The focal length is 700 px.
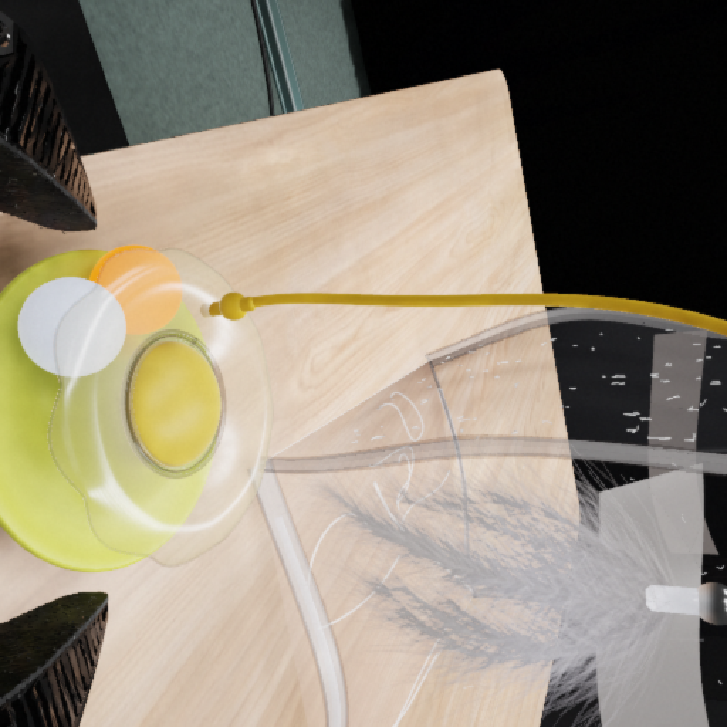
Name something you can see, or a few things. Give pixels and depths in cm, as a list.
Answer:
- yellow-green cat toy (88, 418): 15.1 cm

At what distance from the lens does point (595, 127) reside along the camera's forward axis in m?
1.777

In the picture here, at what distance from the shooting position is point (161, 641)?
24.3 cm

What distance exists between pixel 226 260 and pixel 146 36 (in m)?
1.159

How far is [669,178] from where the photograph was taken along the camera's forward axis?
1767 millimetres

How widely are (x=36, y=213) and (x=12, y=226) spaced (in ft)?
0.147

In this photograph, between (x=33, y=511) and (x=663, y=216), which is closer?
(x=33, y=511)

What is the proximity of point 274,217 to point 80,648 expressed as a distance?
22.4cm

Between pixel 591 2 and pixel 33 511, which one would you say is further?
pixel 591 2

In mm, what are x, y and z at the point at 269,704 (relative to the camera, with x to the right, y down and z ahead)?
(-40, 145, 296)

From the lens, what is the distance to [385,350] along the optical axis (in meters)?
0.433

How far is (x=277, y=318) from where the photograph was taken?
32.6 centimetres

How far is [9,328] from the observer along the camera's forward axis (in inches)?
6.54

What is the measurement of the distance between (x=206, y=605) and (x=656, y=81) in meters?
1.825

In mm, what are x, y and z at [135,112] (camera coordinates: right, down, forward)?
(-399, -439, 1217)

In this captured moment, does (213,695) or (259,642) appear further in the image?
(259,642)

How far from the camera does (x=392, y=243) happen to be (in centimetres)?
45.6

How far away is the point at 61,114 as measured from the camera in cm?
15.6
